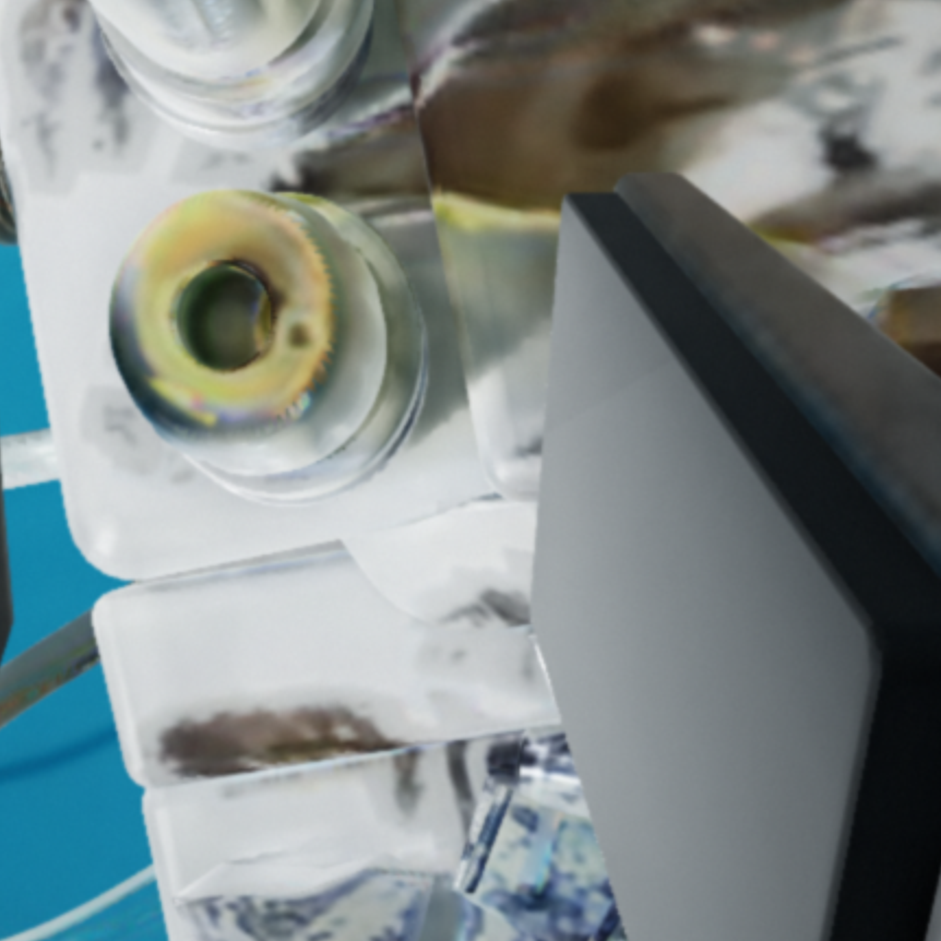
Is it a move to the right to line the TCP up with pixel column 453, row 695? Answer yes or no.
Yes
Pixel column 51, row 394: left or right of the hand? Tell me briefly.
Should be left.
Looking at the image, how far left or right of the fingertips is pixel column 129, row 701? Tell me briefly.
Just about 1.3 cm left.
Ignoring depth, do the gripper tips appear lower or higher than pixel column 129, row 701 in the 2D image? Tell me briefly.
In the 2D image, the gripper tips appear higher than pixel column 129, row 701.
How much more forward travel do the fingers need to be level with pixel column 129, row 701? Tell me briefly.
2.8 cm from the fingertips.
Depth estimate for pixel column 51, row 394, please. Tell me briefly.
Roughly 12.8 cm.
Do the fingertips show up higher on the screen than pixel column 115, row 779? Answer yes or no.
Yes.
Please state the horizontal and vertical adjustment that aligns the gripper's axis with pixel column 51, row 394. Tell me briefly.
It's 1.9 cm left and 1.1 cm down.
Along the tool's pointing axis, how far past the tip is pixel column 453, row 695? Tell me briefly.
2.6 cm from the fingertips.
